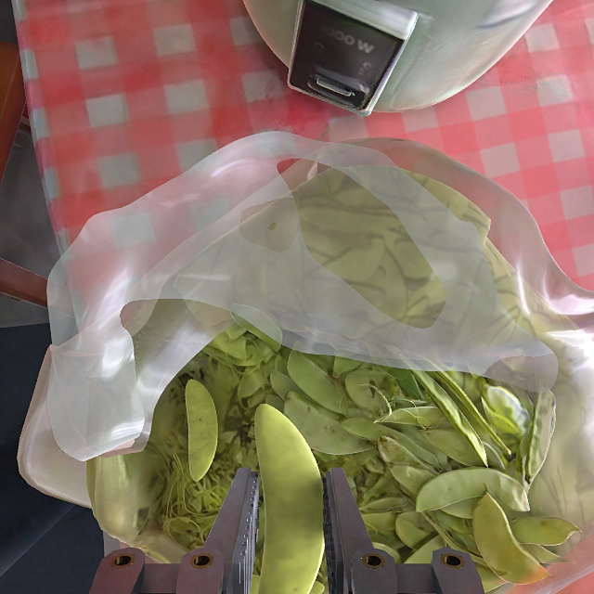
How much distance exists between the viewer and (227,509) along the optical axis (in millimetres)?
157

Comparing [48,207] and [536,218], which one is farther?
[536,218]

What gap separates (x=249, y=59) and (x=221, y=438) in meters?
0.364

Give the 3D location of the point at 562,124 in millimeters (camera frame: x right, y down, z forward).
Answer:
(279, -181, 511)

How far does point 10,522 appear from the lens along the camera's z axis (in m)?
0.581

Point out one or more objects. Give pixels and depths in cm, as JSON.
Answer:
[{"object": "green pea pod", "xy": [303, 486], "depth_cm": 18.0}, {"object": "loose pea pod", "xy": [453, 492], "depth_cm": 35.5}]

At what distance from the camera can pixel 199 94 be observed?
47.7 centimetres

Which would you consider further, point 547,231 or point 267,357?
point 547,231

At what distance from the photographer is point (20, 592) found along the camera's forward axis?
870mm

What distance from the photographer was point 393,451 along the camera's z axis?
36.3cm

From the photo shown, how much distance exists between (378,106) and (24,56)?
34.0cm

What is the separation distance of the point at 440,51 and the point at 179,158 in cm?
25.0

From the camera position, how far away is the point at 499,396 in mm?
361

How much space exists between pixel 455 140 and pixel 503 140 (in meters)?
0.052

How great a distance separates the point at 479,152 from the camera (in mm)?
500

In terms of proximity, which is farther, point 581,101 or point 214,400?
point 581,101

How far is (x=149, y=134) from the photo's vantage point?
47.0cm

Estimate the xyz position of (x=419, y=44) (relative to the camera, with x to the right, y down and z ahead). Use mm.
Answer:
(88, -183, 352)
